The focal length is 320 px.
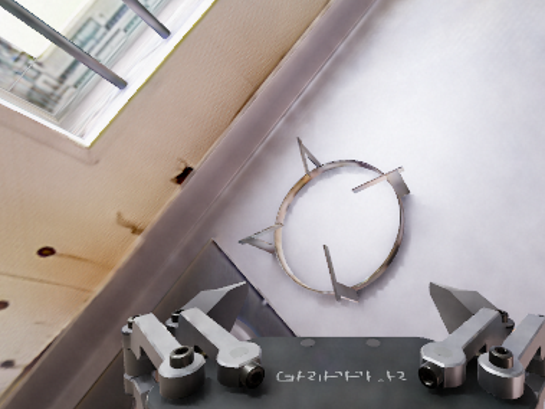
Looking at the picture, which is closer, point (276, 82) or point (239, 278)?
point (239, 278)

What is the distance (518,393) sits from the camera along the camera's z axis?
0.214ft

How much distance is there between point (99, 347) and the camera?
0.61 m

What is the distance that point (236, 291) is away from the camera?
0.17 meters

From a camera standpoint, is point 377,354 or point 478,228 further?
point 478,228

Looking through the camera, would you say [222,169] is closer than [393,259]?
No

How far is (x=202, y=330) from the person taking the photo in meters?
0.10

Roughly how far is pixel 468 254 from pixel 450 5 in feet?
1.30

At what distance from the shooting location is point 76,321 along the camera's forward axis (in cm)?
56.6

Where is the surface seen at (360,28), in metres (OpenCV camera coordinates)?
(0.158, -0.314, 0.552)

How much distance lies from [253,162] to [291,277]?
22.9cm

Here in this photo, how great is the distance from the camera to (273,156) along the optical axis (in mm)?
552

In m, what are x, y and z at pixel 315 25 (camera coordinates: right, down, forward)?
(0.074, -0.293, 0.521)

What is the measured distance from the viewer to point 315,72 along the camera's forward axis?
0.57 meters

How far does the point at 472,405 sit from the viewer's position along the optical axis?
0.07 meters

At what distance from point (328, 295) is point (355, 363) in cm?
32.9

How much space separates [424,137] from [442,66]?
119 mm

